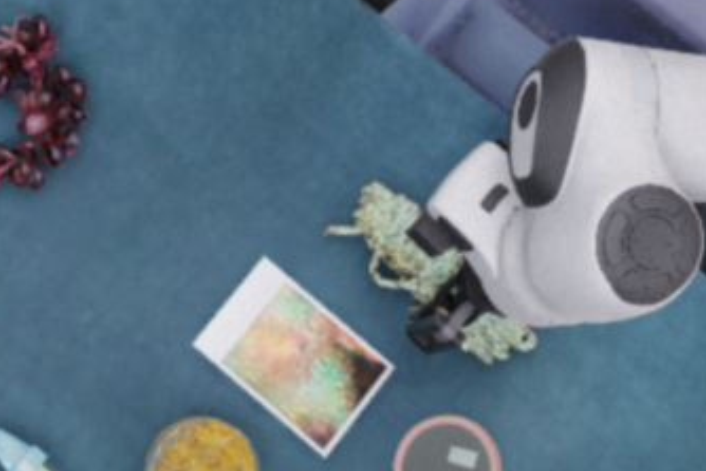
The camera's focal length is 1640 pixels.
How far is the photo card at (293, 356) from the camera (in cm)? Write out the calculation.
Actual span: about 13.8 cm
Edge pixels: (228, 301), (359, 411)
Apparent span = sqrt((359 - 228)^2 + (411 - 301)^2) = 171 px
Distance from the camera = focal length * actual span / apparent span = 1640 * 13.8 / 171 = 132.4 cm
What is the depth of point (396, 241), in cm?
130.7
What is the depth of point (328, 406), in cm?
130.8
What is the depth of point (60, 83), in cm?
128.5
